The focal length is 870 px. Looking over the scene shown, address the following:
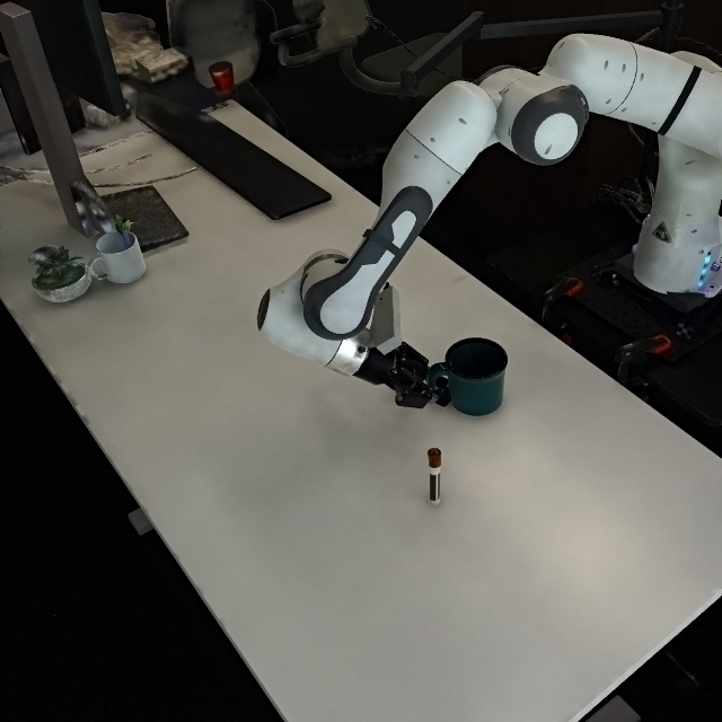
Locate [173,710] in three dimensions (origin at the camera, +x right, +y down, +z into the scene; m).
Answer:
(-0.434, 0.808, 2.011)

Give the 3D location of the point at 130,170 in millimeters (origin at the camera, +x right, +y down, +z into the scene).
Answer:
(-582, -480, 2195)

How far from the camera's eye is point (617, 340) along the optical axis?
1568 millimetres

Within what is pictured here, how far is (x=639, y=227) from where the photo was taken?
72.13 inches

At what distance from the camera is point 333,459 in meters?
1.43

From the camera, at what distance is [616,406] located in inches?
57.95

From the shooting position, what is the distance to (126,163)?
7.136 feet

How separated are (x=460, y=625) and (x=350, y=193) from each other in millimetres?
1149

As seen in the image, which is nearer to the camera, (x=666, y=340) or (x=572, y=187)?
(x=666, y=340)

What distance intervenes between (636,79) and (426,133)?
12.72 inches

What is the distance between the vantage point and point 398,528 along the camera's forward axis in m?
1.32

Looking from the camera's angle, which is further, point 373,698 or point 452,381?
point 452,381

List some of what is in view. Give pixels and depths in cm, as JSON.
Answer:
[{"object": "planter", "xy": [62, 278], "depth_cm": 180.4}, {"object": "white mug", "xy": [120, 264], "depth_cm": 179.9}, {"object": "long black slab", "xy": [244, 163], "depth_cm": 216.2}, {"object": "dark teal mug", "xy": [472, 378], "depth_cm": 141.2}]

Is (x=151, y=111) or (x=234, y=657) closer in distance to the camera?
(x=234, y=657)

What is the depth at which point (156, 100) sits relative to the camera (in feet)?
8.08

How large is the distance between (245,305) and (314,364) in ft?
0.79

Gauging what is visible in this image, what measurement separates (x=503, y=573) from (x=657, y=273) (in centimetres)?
65.7

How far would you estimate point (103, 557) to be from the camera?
2.35 m
